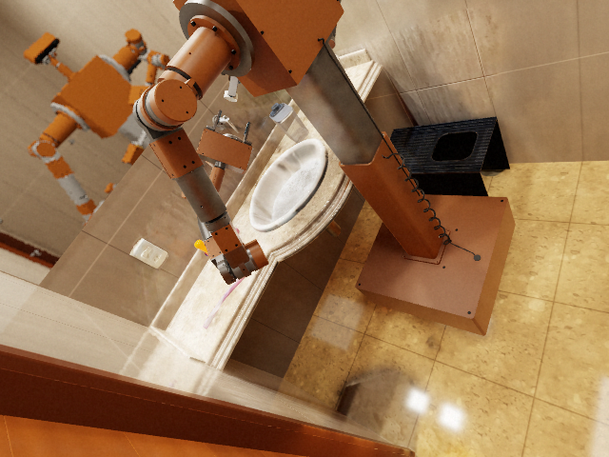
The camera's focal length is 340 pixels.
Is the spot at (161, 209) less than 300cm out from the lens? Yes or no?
yes
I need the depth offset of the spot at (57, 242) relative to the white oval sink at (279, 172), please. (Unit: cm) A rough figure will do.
approximately -46cm
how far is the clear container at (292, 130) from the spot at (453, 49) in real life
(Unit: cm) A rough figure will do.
approximately 76cm
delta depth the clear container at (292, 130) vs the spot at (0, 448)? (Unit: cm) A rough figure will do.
approximately 116cm
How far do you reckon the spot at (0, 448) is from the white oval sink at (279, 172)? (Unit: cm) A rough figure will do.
approximately 133cm
